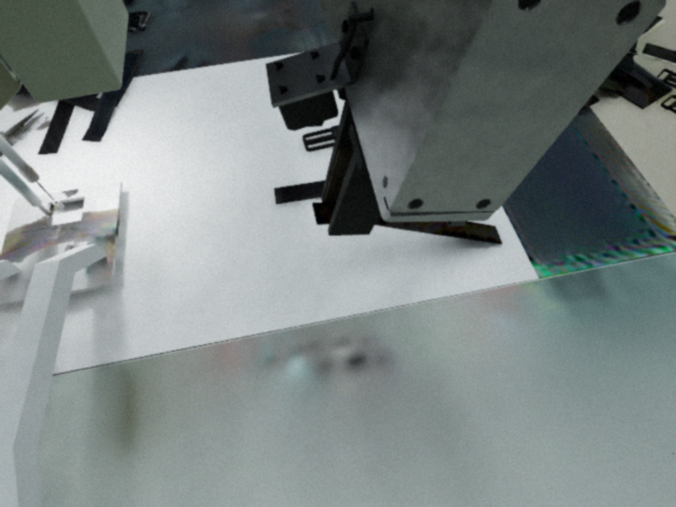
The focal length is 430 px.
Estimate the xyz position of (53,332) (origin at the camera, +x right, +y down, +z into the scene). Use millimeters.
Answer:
(-155, 43, 234)

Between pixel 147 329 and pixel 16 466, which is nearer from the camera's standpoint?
pixel 16 466

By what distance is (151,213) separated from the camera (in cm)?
34.6

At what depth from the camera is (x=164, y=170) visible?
371 millimetres

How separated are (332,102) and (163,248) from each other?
8.09 inches

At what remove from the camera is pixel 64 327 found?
0.972ft

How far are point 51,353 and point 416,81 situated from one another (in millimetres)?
228

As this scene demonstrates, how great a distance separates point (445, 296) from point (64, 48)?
257mm

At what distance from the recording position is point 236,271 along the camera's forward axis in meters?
0.32

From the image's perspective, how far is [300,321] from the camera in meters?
0.29

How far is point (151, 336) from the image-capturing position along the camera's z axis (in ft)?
0.95

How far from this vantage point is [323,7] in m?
0.22

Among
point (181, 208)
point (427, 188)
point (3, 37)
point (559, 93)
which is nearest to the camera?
point (559, 93)

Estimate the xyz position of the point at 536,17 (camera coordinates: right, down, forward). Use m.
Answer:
(0.044, -0.052, 0.095)

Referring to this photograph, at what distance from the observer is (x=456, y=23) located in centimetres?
10.3

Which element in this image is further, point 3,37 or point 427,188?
point 3,37

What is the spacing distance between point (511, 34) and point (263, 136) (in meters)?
0.32
